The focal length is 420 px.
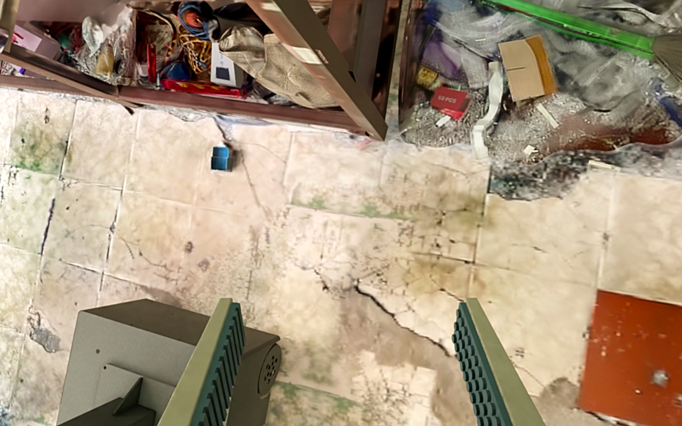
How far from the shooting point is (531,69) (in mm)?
1095

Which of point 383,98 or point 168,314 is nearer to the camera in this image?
point 383,98

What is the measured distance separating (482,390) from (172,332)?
1.095 m

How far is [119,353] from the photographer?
1.078 meters

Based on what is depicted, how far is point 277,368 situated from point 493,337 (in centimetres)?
120.3

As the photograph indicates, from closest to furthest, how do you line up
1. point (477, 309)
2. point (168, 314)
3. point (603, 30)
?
point (477, 309) → point (603, 30) → point (168, 314)

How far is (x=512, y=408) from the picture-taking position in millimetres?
109

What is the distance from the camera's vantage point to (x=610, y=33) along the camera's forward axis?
3.301 feet

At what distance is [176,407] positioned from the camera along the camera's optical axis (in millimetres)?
110

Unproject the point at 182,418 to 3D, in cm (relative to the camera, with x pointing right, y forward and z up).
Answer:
(-4.0, 10.7, -5.2)

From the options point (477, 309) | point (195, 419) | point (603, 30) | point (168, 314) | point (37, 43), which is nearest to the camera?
point (195, 419)

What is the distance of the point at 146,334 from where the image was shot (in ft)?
3.474

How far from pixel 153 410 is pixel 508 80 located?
4.016 ft

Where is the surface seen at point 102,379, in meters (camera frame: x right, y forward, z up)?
(-0.614, 1.076, -0.427)

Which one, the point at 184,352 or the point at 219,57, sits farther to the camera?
the point at 219,57

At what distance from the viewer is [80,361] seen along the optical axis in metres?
1.110

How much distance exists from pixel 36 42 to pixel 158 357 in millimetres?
1220

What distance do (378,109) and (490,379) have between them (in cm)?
107.8

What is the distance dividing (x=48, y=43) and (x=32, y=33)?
0.062 metres

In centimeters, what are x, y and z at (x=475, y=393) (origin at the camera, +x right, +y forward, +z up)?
(4.2, 13.0, -5.6)

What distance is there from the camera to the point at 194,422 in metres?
0.107

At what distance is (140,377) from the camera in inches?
40.95

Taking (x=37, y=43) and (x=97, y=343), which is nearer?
(x=97, y=343)
